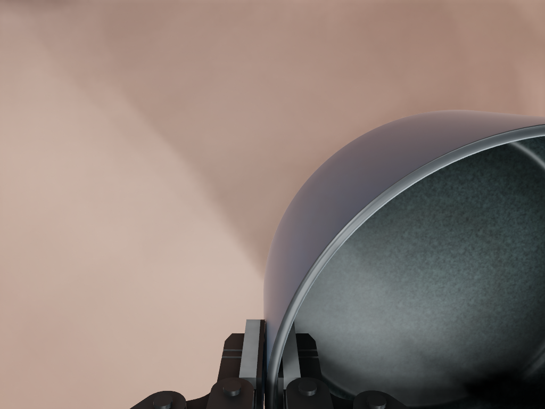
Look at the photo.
3D distance between pixel (504, 63) and pixel (343, 210):
6.5 in.
distance camera to pixel (328, 19):
9.8 in.
pixel (213, 400) z distance from camera:
5.4 in.
sensor-to-pixel (258, 341) distance:
6.6 in.
distance from camera to pixel (493, 285):
9.7 in.
pixel (504, 63) distance from lens:
10.2 in.
